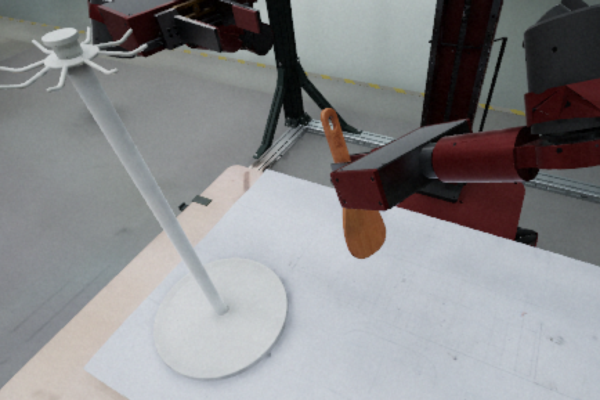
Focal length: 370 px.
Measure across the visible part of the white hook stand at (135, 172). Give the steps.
Real size ≈ 44.7 cm
Edges: (49, 32), (255, 365)
Size in the image = sqrt((255 - 49)^2 + (365 - 32)^2) = 392 px
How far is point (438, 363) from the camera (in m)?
0.529
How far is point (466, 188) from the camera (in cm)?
120.9
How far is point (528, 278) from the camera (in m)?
0.614
